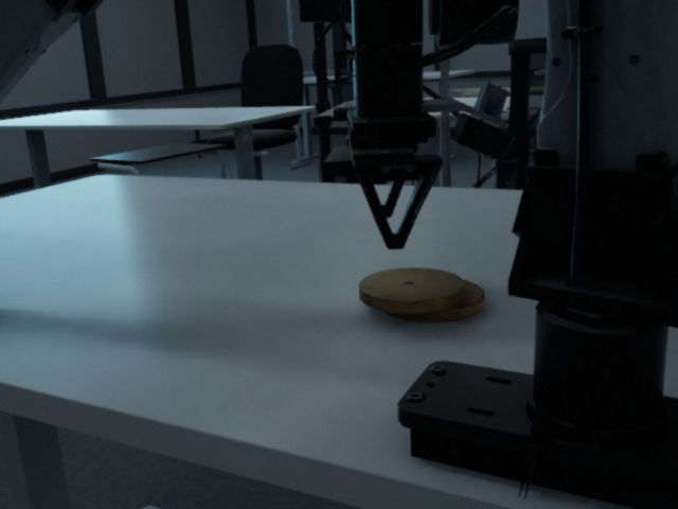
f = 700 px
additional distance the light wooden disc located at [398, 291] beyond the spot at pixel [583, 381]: 26 cm.
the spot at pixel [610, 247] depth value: 34 cm.
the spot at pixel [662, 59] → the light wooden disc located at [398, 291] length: 33 cm.
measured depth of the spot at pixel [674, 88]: 31 cm.
